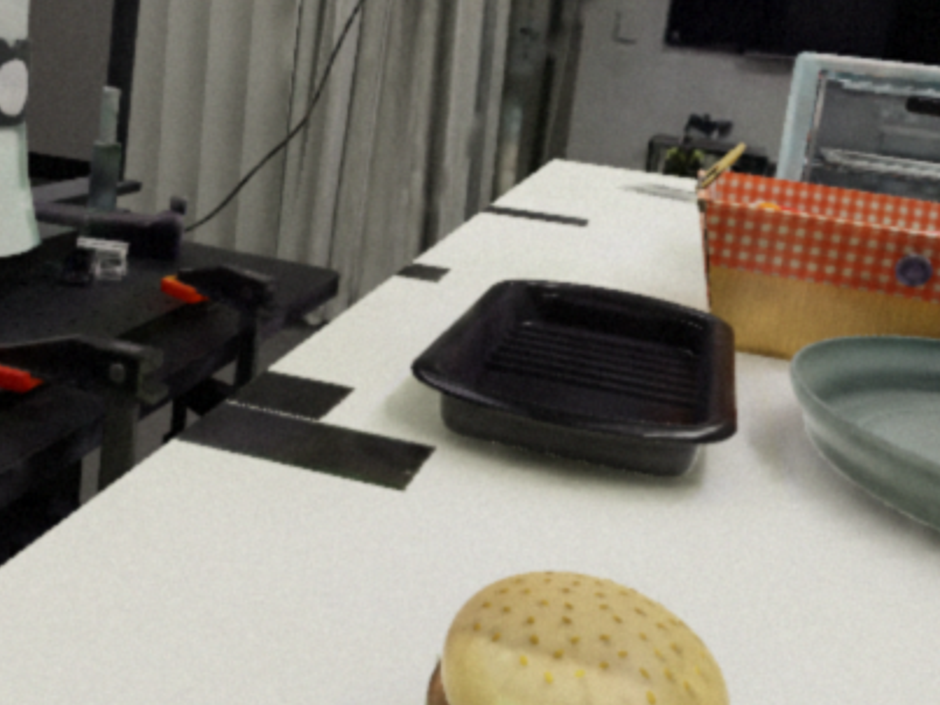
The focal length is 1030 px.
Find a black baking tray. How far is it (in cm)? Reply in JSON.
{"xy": [614, 391], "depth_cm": 56.5}
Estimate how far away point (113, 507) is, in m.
0.381
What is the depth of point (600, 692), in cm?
20.2
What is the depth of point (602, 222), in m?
1.106
